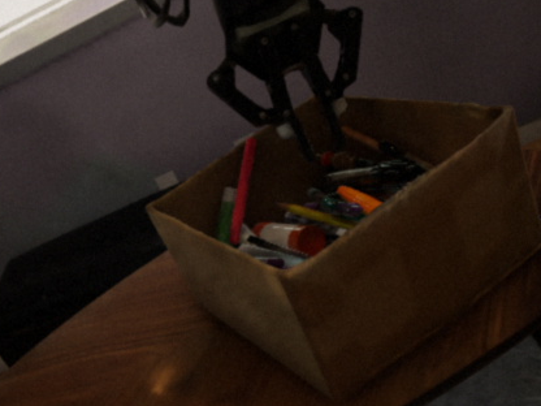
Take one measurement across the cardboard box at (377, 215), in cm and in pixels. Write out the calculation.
Actual span ≈ 25.7 cm
Endpoints: (220, 320), (516, 123)
Span in the image = √((516 − 220)² + (320 − 123)²) = 356 px
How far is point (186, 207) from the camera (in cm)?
60.7
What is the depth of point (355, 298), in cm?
41.9
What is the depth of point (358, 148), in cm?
62.8
